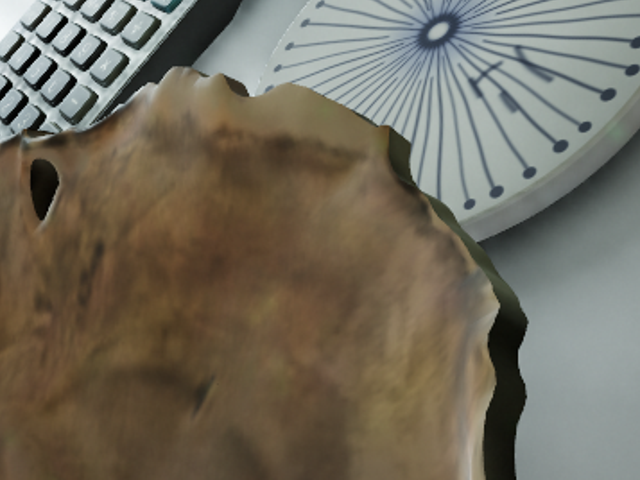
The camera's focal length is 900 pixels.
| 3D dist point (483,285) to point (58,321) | 9.8 centimeters. |
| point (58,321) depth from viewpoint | 15.7 centimeters. |
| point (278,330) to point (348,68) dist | 10.3 centimeters. |
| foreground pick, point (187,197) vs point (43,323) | Point (187,197). |
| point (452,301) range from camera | 8.4 centimeters. |
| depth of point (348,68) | 20.0 centimeters. |
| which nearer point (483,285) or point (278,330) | Point (483,285). |
